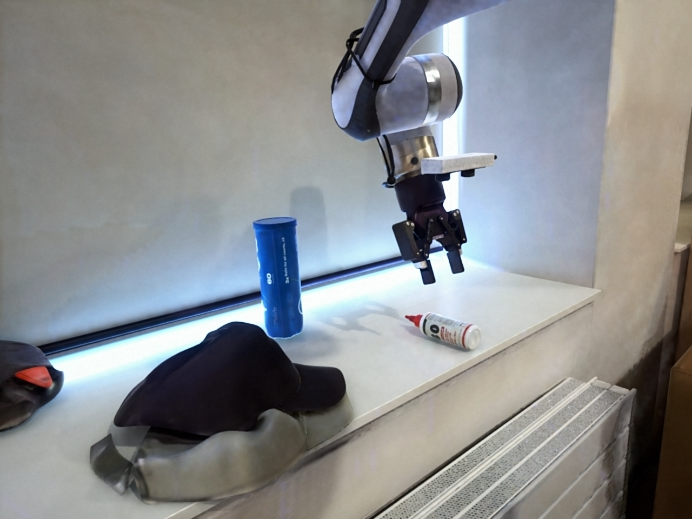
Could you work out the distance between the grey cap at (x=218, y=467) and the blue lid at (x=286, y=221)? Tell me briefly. Best guess: 0.433 meters.
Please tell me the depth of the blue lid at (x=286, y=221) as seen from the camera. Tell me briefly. Roughly 0.782 meters from the viewpoint.
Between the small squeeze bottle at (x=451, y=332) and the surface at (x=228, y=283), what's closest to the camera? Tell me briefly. Going with the small squeeze bottle at (x=451, y=332).
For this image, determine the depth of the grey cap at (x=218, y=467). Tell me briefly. Approximately 0.449 meters.
